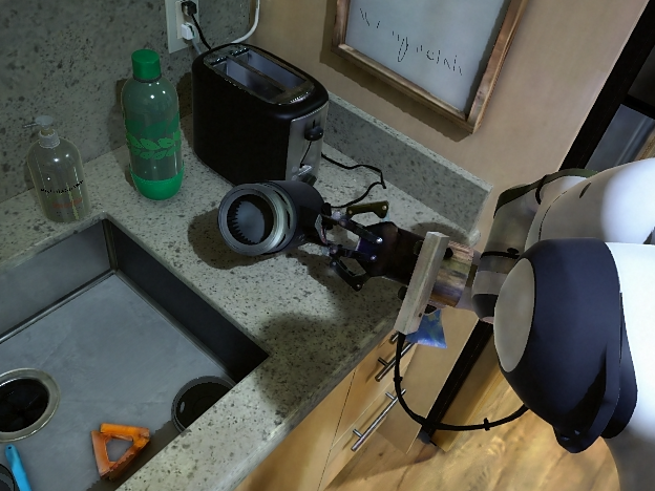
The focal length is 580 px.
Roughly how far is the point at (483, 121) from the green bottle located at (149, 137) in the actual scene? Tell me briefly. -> Best guess: 530mm.
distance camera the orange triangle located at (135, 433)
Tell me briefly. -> Roughly 861mm from the viewpoint.
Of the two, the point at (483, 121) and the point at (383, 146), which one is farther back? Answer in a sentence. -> The point at (383, 146) lies farther out.
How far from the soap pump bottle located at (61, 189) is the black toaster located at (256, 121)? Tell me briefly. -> Straight line: 316mm.
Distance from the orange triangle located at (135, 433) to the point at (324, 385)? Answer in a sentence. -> That's roughly 299mm.
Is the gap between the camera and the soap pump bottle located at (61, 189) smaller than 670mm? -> nope
